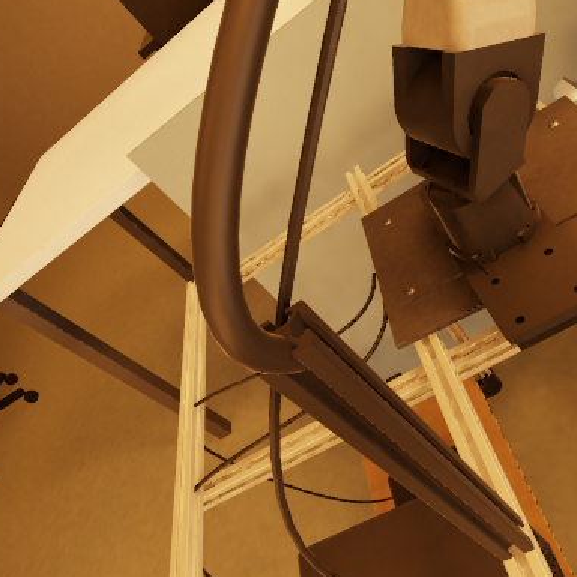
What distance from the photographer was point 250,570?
1.055 m

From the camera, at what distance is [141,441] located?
1592mm

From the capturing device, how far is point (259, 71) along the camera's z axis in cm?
12.0

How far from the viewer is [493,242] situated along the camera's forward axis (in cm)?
35.5

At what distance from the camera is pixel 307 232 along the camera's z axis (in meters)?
0.674

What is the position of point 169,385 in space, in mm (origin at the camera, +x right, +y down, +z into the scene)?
(-293, 247, 1246)

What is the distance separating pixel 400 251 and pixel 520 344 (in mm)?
163

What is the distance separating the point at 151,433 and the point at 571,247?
1489mm

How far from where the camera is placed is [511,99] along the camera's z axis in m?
0.288

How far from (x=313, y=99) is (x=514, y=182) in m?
0.256

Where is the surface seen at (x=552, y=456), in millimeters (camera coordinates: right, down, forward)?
(459, 294, 823)

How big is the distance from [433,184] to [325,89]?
0.245 meters

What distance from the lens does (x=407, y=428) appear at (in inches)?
6.94

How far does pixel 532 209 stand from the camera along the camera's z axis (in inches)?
14.21

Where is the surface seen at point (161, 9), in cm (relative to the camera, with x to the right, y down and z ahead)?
(-33.7, -74.6, 142.3)

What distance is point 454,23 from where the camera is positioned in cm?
27.2

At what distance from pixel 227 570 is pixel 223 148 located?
1.188 meters

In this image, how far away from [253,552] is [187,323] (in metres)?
0.689
